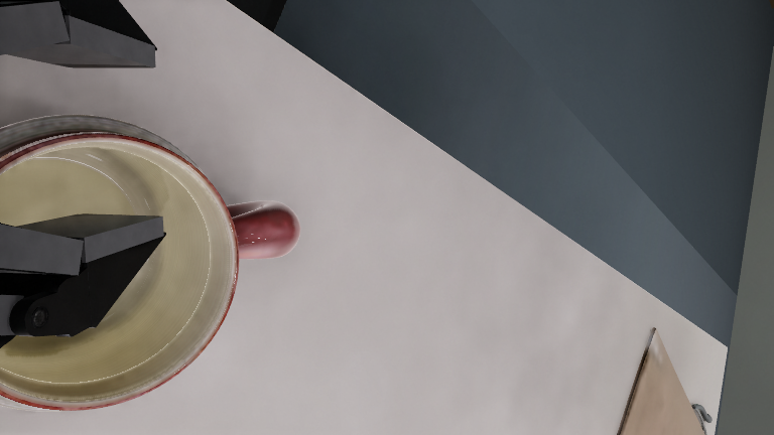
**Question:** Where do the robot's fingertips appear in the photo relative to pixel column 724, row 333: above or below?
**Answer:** The robot's fingertips appear above pixel column 724, row 333 in the photo.

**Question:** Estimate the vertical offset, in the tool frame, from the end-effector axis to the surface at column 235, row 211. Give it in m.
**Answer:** Looks like 0.031 m down.

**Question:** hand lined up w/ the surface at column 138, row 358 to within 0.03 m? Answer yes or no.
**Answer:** No

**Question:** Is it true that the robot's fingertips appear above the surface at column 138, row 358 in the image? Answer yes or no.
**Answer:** Yes.

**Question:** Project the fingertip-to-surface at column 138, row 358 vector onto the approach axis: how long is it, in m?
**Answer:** Close to 0.023 m.

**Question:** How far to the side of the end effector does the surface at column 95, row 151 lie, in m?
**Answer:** Roughly 0.047 m left.

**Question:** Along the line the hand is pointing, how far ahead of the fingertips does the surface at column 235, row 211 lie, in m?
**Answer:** 0.078 m more.

